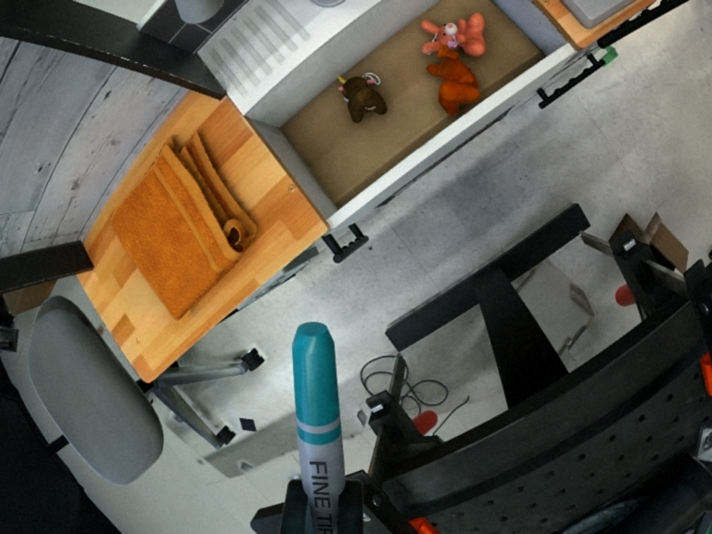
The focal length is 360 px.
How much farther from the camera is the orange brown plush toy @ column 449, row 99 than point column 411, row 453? 4.0 inches
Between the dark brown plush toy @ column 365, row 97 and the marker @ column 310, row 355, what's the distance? 15.1 inches
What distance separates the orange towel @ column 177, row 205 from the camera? 15.0 inches
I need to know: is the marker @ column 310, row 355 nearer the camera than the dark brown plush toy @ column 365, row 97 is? yes
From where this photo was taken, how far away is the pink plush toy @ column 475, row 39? 13.5 inches
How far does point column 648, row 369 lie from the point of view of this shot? 7.4 inches
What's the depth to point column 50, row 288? 52.4 inches
